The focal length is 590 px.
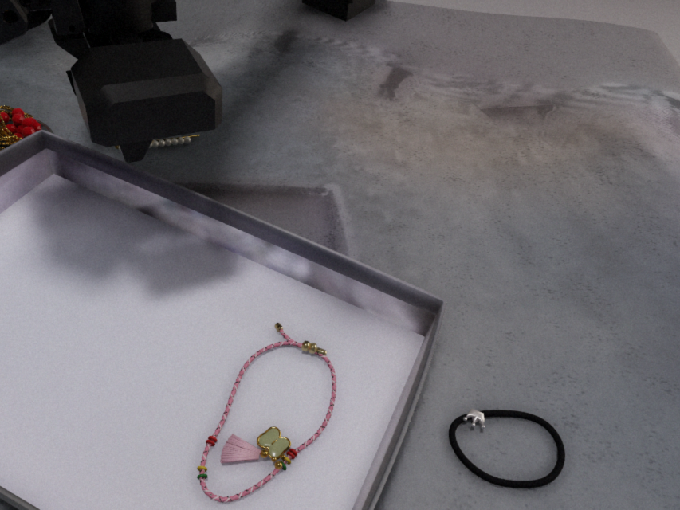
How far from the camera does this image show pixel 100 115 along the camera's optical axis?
0.249m

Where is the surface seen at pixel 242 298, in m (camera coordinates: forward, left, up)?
(0.375, 0.062, -0.028)

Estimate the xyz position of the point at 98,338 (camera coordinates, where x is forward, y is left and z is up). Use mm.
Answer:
(341, 142, -49)

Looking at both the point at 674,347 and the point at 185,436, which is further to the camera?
the point at 674,347

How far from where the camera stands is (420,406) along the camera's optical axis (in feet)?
1.139

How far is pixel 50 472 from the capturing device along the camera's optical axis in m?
0.288

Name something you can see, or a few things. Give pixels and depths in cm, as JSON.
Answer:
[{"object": "pink cord bracelet", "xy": [233, 445], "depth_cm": 30.7}, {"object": "black hair tie", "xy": [459, 453], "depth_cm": 32.7}, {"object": "gold chain", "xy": [17, 133], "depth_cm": 43.5}]

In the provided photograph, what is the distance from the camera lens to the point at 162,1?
29.8 centimetres

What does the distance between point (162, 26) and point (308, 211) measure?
1.230 feet

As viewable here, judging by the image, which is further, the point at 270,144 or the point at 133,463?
the point at 270,144

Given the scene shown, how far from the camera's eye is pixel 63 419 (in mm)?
306

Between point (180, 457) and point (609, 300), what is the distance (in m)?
0.295

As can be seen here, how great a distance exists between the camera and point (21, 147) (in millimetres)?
394

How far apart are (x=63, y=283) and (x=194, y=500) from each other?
0.535ft

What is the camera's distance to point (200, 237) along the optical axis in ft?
1.323

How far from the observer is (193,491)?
29.2cm

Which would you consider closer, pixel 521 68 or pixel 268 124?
pixel 268 124

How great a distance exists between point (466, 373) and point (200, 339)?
16.4 cm
